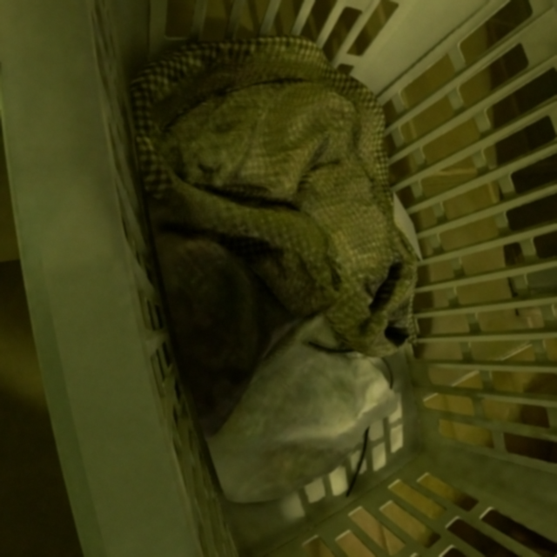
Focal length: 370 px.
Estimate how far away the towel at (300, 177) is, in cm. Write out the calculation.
Actual size ≈ 30.7 cm
Opposite edges: (157, 57), (416, 274)
Apparent size = √((416 - 157)² + (274 - 57)²) = 338 px
Depth = focal length × actual size / apparent size = 370 × 30.7 / 338 = 33.6 cm
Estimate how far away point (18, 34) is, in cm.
11.1
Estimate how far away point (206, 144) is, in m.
0.30
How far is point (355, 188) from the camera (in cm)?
40.7
